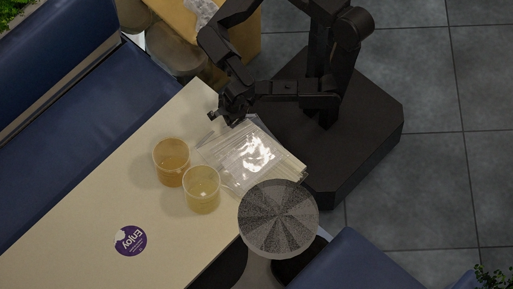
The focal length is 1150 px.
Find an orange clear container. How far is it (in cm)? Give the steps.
Position in the image: (166, 159)
Edges: (169, 136), (173, 187)
Apparent span = √((173 - 169)² + (187 - 136)²) = 51 px
Actual span ≈ 20.6 cm
Depth = focal length × actual span / apparent span = 1150 × 20.6 / 51 = 464.5 cm
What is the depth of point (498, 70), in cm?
569.4
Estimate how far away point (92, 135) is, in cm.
488.2
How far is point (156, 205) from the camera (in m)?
4.406
